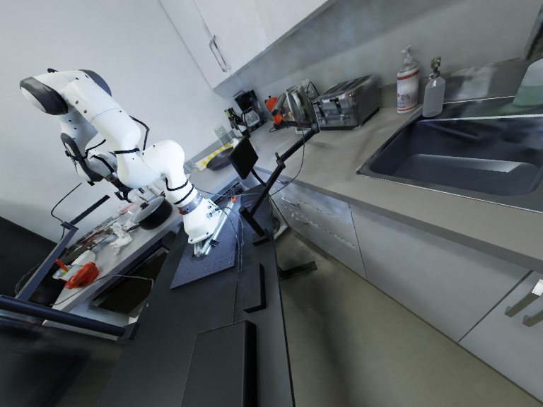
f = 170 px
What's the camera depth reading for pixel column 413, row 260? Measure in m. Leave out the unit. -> 0.610
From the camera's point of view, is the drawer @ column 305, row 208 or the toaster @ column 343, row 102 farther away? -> drawer
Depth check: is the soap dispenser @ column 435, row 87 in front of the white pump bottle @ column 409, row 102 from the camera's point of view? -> yes
